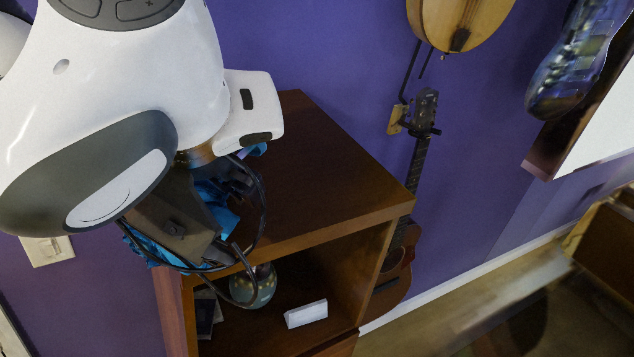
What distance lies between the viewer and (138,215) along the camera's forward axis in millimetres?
336

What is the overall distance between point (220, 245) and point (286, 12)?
58.5 centimetres

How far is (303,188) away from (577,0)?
3.169 ft

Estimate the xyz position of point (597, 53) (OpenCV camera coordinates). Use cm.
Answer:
(86.5, -38.5, 118.3)

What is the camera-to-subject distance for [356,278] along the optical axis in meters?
0.80

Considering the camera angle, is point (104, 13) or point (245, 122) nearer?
point (104, 13)

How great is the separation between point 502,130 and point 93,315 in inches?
60.06

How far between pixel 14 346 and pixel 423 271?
1689 millimetres

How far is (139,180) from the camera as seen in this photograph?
24.5 centimetres

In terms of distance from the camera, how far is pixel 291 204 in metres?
0.56

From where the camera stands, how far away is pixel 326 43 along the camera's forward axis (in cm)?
86.1

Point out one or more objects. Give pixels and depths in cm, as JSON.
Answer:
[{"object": "guitar", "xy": [577, 66], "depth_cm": 115.0}, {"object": "dimmer switch", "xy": [59, 242], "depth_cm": 80.8}]

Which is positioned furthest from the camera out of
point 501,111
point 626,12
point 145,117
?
point 501,111

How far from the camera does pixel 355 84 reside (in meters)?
0.98

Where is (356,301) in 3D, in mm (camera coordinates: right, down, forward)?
(84, 263, 820)

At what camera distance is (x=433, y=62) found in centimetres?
108.1

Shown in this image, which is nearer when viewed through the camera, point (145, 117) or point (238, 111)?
point (145, 117)

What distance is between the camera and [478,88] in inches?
50.12
